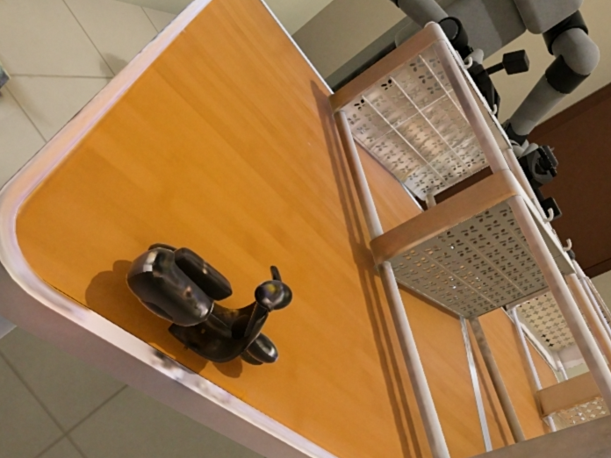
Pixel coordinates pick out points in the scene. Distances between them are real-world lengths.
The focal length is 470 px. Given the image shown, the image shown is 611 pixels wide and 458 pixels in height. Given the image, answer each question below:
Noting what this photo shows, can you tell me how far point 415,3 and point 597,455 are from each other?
0.942 m

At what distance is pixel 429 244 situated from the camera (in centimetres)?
53.3

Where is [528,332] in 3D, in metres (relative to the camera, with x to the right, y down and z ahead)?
(0.590, 0.273, 1.160)

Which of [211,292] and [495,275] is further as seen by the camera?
[495,275]

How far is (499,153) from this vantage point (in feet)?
1.657

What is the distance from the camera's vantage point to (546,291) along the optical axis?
103.3 cm

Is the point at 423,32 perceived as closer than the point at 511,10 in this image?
Yes

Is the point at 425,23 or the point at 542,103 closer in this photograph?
the point at 425,23

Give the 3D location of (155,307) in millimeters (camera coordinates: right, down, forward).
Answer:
(-80, 43, 260)

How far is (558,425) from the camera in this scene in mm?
926

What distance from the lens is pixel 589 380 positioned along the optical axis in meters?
0.838

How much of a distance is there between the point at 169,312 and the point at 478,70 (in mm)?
806

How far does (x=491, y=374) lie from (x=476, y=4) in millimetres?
845

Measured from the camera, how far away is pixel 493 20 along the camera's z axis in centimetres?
109.6

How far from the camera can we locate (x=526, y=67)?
87.1 cm

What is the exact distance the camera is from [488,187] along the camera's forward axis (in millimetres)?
491

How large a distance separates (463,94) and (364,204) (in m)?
0.181

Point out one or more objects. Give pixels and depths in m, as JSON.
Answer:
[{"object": "black toy motorbike", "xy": [212, 331], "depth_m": 0.291}]
